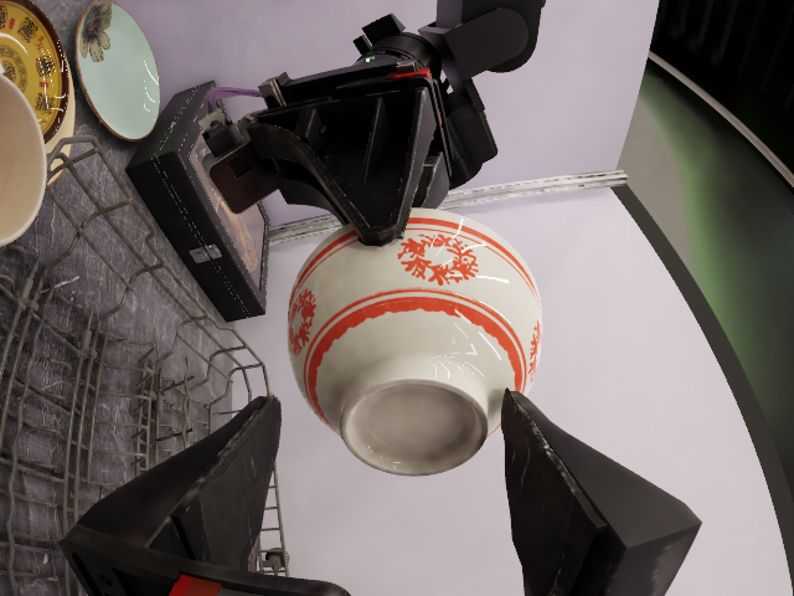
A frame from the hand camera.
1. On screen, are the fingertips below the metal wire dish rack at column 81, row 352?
yes
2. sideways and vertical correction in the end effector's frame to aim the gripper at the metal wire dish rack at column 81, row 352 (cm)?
27.7 cm left and 2.5 cm down
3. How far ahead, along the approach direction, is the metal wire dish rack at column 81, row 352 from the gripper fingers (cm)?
13.6 cm
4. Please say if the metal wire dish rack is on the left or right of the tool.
left
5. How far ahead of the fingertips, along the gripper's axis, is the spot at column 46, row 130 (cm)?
12.5 cm
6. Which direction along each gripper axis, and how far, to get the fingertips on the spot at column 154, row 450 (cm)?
26.9 cm left, 16.1 cm down and 20.5 cm forward
